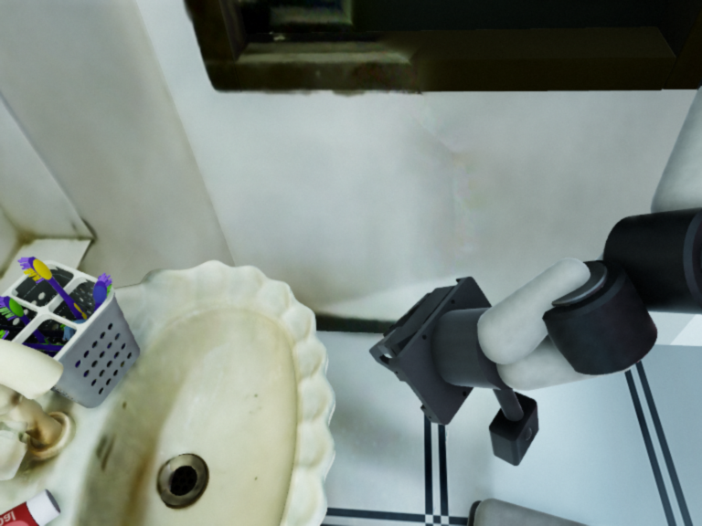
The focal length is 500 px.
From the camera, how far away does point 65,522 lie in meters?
0.545

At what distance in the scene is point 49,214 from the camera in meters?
0.716

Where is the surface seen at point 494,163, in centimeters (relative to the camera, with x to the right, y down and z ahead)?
(30.5, -21.0, 106.5)

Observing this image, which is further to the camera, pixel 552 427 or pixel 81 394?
pixel 552 427

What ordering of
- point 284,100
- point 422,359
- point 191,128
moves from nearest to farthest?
1. point 422,359
2. point 284,100
3. point 191,128

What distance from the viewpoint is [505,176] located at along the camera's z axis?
1.089 m

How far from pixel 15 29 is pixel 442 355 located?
0.619 metres

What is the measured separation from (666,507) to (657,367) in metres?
0.406

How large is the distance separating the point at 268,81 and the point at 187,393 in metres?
0.581

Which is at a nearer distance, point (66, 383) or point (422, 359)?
point (422, 359)

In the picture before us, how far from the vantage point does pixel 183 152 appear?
3.464 feet

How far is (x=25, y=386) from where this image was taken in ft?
1.350

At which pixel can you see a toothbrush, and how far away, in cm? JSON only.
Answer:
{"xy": [37, 268], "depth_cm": 52.7}

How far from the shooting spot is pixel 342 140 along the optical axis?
1.048 m

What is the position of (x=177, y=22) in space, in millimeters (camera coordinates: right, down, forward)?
(-303, -421, 879)

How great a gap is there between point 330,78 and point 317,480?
27.49 inches

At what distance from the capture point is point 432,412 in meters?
0.362

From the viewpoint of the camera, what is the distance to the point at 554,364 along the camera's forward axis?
0.320m
